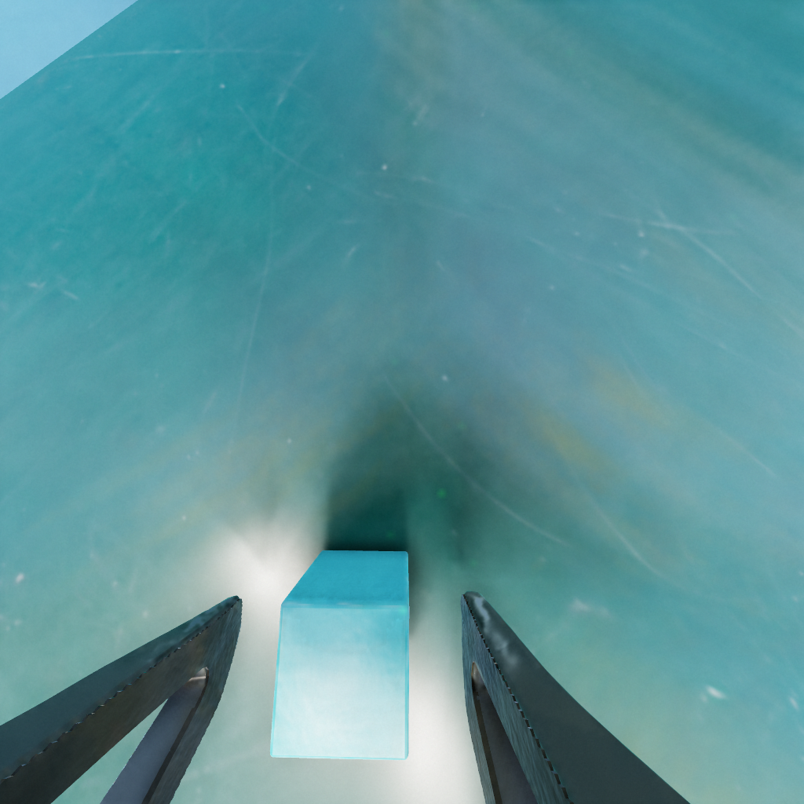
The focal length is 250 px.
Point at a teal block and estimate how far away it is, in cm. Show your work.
Location: (358, 662)
Endpoints: (277, 653), (408, 655)
Size in the image = √((408 − 277)² + (655 − 653)²) = 131 px
Real size ≈ 2.9 cm
Distance from the camera = focal length × real size / size in the image = 250 × 2.9 / 131 = 5.5 cm
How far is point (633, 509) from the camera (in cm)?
8.7
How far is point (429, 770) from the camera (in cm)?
7.6
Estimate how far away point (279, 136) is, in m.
0.114
